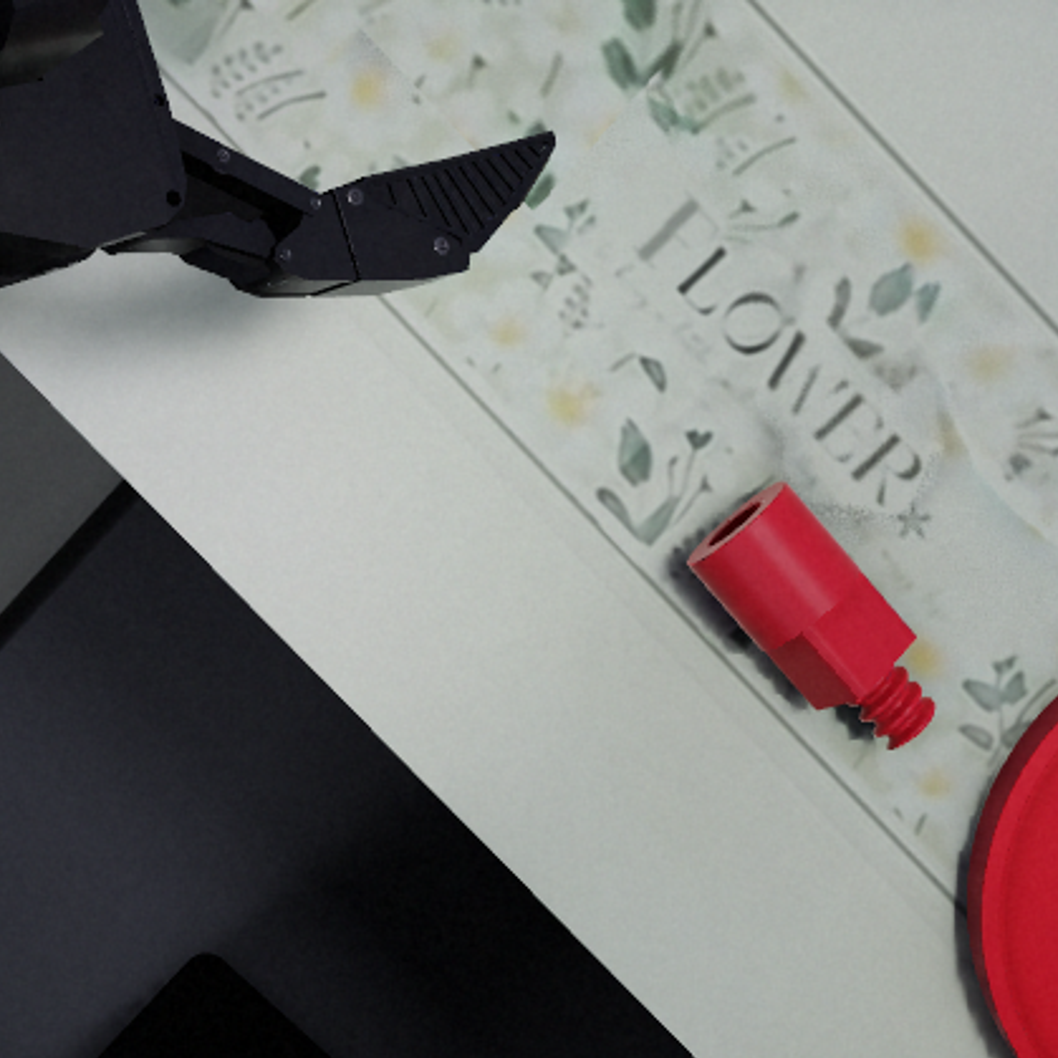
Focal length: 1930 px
> Length of the red threaded column near (791, 602)?
Approximately 3.7 in
> Wider than 2.1 in? I mean the red threaded column near (791, 602). (yes/no)
No
> How far from the camera would you say the red threaded column near (791, 602) is?
Approximately 24.5 in
